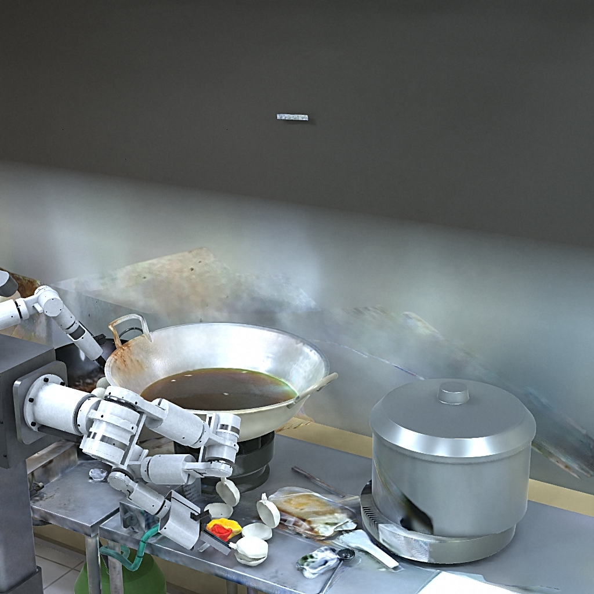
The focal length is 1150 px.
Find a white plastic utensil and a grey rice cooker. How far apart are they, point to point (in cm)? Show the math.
White plastic utensil: pixel (351, 535), depth ≈ 296.5 cm
Grey rice cooker: pixel (461, 444), depth ≈ 273.8 cm
Gap across the image ≈ 36.4 cm
Depth gap = 296.5 − 273.8 = 22.7 cm
Straight-line distance = √(gap across the image² + depth gap²) = √(36.4² + 22.7²) = 42.9 cm
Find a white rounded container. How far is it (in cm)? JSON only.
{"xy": [274, 517], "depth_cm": 294.7}
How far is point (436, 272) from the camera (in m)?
3.268
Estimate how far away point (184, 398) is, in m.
3.241
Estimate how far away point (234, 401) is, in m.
3.222
